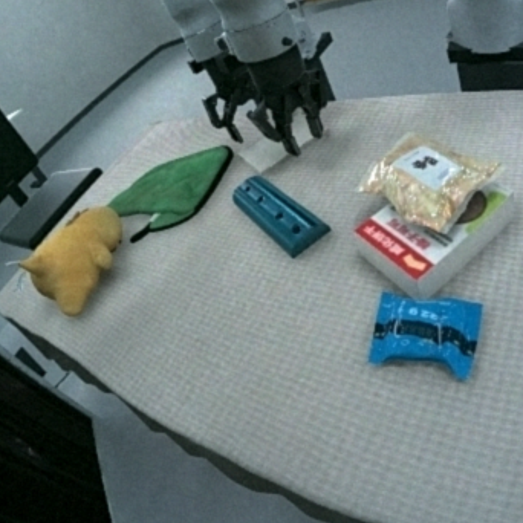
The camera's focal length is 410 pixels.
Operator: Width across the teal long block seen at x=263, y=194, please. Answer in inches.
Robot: 2 inches
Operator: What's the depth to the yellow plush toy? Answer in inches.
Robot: 22 inches
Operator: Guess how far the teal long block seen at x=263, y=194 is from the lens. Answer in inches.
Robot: 22 inches
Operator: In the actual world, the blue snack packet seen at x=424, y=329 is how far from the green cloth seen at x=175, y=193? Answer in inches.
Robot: 19 inches
